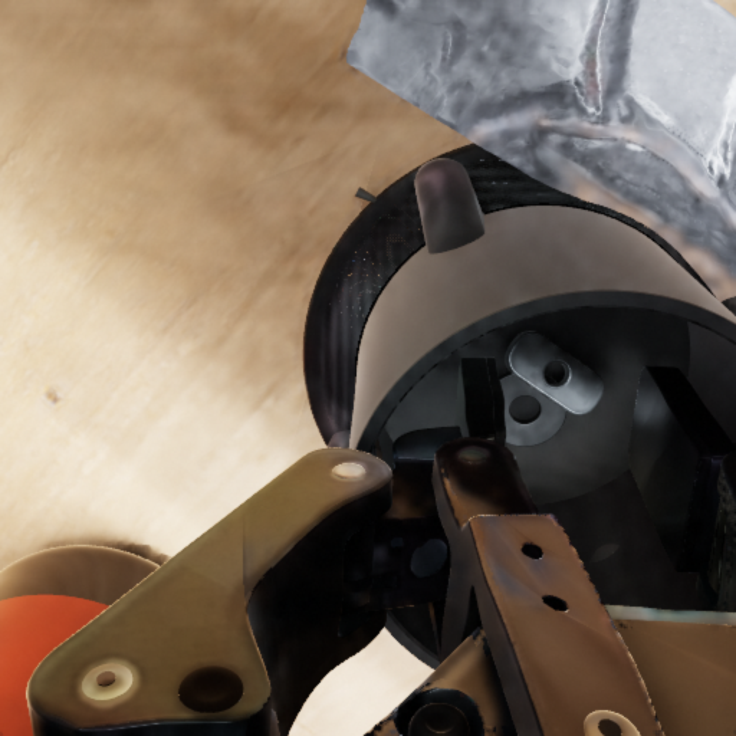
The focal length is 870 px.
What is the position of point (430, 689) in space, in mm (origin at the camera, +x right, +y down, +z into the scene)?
(7, 34, 92)

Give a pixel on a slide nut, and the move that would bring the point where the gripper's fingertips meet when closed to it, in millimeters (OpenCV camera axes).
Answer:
[572,387], offset (7, -4, 22)

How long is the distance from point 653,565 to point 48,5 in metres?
0.17

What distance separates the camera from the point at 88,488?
0.23 metres

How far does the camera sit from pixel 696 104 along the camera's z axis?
0.18 m

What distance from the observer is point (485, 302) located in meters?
0.14

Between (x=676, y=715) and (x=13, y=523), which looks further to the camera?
(x=13, y=523)

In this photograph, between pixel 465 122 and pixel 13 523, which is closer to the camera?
pixel 465 122

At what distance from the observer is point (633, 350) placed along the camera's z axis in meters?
0.20

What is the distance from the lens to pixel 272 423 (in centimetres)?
21.5

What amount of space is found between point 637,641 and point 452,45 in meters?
0.13

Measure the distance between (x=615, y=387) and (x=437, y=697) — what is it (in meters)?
0.12

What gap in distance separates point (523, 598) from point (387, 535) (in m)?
0.04

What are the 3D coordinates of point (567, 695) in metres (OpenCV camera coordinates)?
(0.018, 0.030, 0.079)

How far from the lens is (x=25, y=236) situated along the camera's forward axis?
200mm

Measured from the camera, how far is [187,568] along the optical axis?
0.10 metres

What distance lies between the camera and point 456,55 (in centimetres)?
17.9

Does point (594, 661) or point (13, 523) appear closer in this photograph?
point (594, 661)
